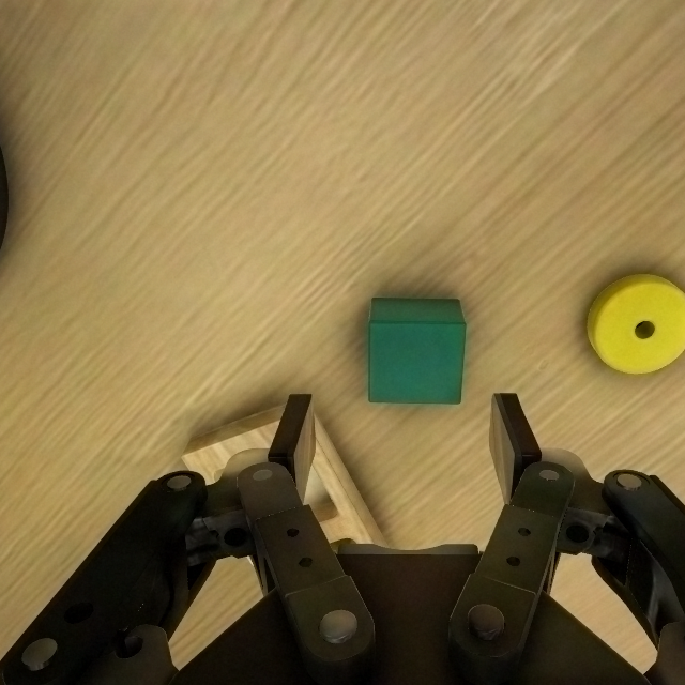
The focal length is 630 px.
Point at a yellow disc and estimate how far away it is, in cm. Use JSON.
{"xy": [620, 303], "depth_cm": 22.6}
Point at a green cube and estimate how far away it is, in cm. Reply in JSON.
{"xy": [419, 330], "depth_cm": 21.5}
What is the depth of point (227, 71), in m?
0.205
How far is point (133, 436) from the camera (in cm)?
26.2
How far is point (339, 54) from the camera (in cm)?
20.3
